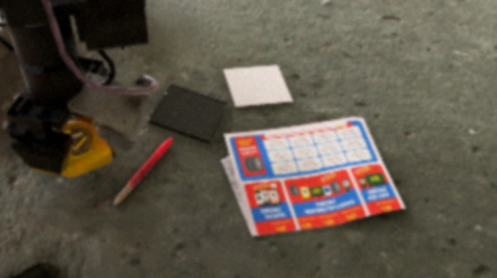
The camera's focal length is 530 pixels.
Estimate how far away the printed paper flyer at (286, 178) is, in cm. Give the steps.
True size ≈ 21.7 cm
Endpoints: (231, 186), (385, 165)
Size in the image = √((385 − 231)² + (186 − 165)²) = 155 px
Depth = focal length × true size ÷ size in the image = 530 × 21.7 ÷ 155 = 74.2 cm
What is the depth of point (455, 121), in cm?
82.0
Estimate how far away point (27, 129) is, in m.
0.54
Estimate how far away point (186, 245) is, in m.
0.64
